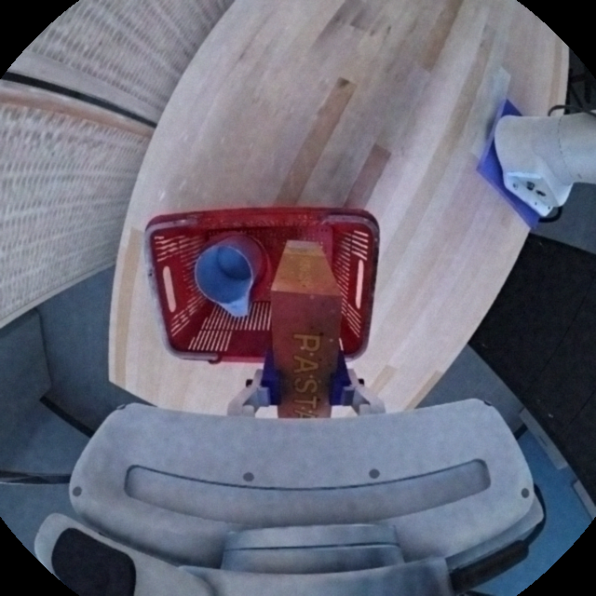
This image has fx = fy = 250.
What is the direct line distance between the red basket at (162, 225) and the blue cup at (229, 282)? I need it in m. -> 0.160 m
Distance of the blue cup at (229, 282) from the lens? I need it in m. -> 0.396 m
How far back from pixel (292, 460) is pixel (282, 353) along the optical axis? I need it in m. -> 0.060 m
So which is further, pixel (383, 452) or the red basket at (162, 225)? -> the red basket at (162, 225)
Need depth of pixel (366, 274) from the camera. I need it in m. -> 0.297 m
